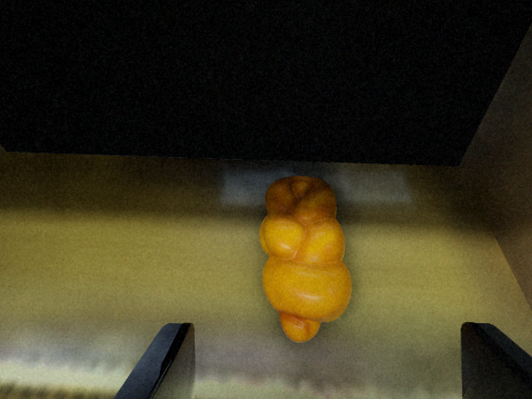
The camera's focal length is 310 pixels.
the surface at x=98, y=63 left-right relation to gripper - Left
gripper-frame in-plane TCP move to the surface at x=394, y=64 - Right: 4.5 centimetres, then up: 9.4 centimetres
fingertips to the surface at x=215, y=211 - 11.0 centimetres
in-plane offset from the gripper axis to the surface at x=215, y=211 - Left: 4.8 centimetres, then up: 1.8 centimetres
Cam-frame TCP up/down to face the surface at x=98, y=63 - Up
